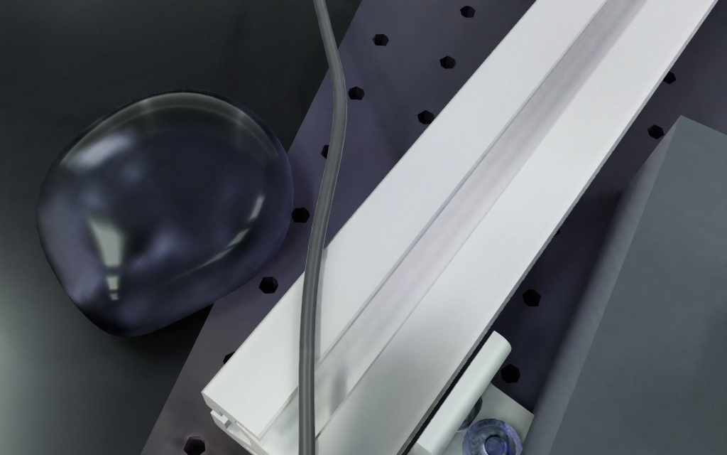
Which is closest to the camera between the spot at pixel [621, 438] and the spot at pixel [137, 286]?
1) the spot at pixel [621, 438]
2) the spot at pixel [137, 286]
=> 1)
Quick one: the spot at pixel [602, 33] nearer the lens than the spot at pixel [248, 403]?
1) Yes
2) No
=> 2)
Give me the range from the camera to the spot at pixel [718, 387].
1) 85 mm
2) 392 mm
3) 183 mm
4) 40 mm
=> 3)
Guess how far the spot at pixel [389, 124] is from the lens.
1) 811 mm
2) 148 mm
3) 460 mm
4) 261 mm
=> 4)
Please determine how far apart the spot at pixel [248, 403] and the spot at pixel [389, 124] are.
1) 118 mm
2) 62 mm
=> 1)
